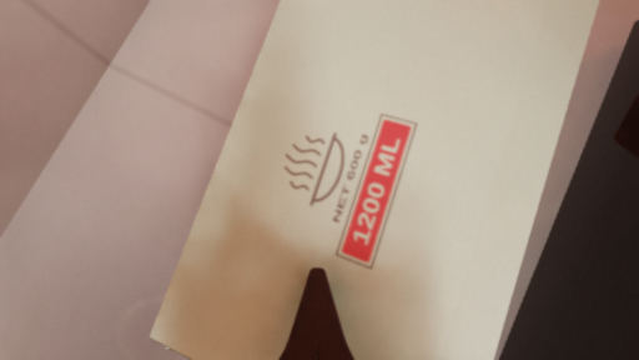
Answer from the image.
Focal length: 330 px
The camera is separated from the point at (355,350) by 121 millimeters.
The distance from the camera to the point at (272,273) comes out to 131 millimeters.
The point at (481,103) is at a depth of 123 millimeters.
